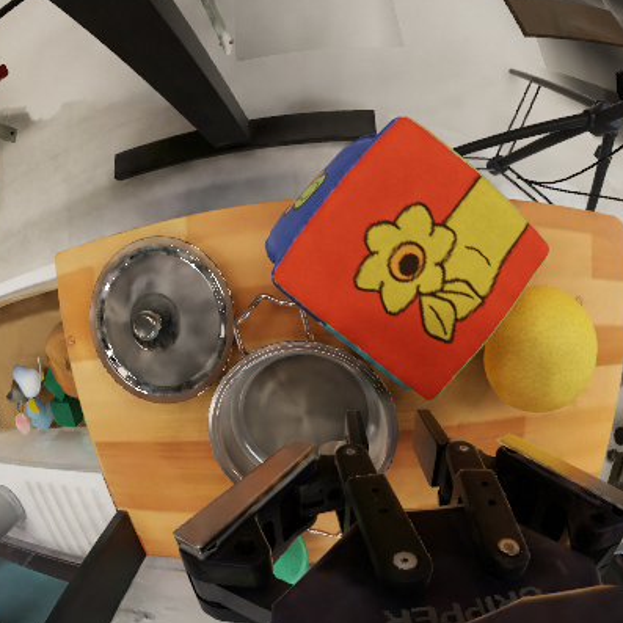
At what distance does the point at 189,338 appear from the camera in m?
0.194

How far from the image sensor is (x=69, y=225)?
779mm

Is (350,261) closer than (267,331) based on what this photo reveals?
Yes

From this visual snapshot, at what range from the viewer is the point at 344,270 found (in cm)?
11.3

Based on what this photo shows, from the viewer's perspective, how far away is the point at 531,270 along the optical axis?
11.1 centimetres

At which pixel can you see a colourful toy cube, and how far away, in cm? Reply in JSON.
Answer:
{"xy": [361, 262], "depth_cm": 11.2}

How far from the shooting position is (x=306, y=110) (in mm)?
722

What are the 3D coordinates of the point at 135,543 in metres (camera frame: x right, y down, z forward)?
(-0.148, 0.178, 0.214)

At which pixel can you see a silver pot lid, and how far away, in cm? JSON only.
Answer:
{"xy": [185, 317], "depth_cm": 19.2}

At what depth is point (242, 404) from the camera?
199 millimetres

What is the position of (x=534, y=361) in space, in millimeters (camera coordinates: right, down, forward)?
(101, 19, 136)

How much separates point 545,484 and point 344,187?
11.9cm

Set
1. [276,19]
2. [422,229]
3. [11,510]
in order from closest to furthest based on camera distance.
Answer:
[422,229] → [11,510] → [276,19]

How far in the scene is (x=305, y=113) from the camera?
688 mm

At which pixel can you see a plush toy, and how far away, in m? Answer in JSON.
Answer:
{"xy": [27, 383], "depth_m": 0.272}

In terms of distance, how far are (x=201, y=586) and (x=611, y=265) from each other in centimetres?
27.7

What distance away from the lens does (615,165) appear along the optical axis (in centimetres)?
67.3

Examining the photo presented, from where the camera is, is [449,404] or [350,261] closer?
[350,261]

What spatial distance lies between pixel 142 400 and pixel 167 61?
17.34 inches

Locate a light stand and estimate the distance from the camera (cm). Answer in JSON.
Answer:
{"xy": [600, 121], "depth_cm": 31.0}

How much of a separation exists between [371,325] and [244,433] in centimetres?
12.6
